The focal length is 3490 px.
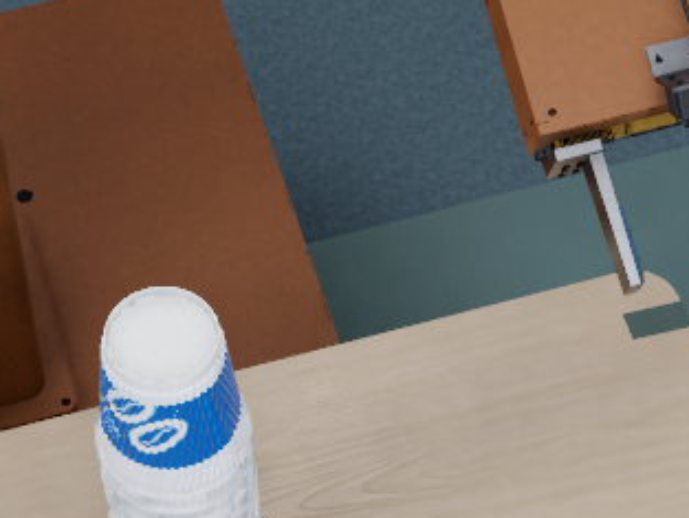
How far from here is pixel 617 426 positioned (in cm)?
205.4

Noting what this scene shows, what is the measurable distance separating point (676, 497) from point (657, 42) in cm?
34.8

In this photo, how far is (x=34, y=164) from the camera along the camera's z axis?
2588mm

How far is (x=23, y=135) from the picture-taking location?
8.539 feet

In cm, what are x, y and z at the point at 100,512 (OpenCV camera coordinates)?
(-14.2, 14.7, 202.9)

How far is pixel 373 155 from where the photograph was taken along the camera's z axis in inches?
114.41

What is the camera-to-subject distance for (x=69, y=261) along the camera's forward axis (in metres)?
2.539

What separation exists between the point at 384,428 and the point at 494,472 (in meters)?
0.071

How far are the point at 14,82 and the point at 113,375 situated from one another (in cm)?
98.2

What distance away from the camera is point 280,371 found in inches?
81.91

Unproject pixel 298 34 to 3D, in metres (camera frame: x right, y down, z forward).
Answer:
(-0.039, -0.191, 2.978)

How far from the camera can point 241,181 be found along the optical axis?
2575 millimetres

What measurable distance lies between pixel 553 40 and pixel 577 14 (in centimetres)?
1.9

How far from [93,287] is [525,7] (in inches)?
31.66

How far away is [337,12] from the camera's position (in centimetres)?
299.0

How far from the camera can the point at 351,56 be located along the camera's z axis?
9.724 feet

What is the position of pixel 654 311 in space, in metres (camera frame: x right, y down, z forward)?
(0.187, 0.032, 2.098)
